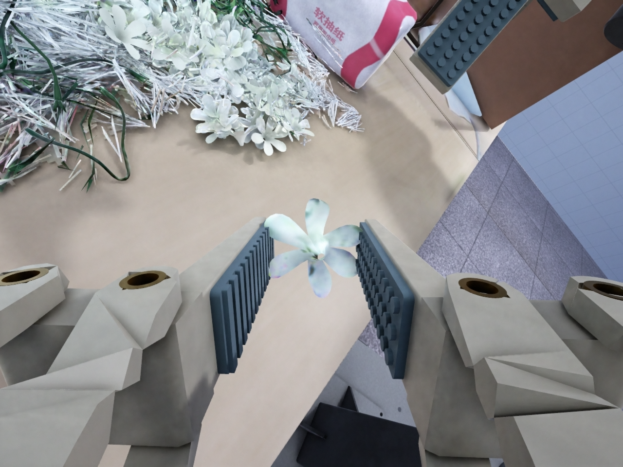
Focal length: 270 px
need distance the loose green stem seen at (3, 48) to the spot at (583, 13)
About 24.9 in
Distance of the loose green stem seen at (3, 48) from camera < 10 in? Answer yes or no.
Yes
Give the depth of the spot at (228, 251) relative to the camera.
About 2.6 in
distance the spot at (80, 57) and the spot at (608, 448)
About 10.4 in
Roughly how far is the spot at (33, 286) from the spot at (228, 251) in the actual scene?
About 1.3 in
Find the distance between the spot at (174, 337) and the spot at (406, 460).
About 19.1 in
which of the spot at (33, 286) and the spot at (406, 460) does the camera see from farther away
The spot at (406, 460)
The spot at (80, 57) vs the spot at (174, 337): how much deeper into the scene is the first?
About 5.4 in
